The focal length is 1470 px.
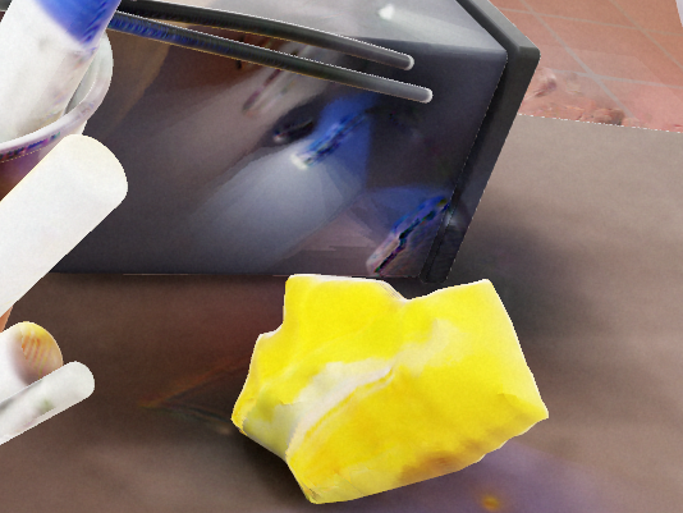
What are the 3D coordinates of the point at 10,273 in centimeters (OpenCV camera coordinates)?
(-4.7, 0.2, 20.4)

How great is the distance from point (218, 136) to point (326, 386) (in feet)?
0.32

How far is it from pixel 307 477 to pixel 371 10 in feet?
0.49

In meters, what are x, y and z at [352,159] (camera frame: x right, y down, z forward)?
(0.003, -0.030, 0.452)

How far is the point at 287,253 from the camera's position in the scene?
464 millimetres

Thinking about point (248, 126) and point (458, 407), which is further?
point (248, 126)

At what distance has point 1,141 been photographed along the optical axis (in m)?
0.28

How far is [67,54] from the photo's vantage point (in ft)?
0.90

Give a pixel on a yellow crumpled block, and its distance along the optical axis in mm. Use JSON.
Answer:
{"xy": [426, 384], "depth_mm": 357}

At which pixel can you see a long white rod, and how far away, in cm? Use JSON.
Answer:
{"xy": [85, 181], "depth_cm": 19.6}

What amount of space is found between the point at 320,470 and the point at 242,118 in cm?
11.0

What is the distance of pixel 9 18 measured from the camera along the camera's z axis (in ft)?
0.91

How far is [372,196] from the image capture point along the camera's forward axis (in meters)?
0.47

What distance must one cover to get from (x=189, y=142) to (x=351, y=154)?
0.05 m

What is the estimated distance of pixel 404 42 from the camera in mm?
436

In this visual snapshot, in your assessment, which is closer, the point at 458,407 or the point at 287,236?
the point at 458,407

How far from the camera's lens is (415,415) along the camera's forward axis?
362 millimetres

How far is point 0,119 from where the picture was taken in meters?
0.28
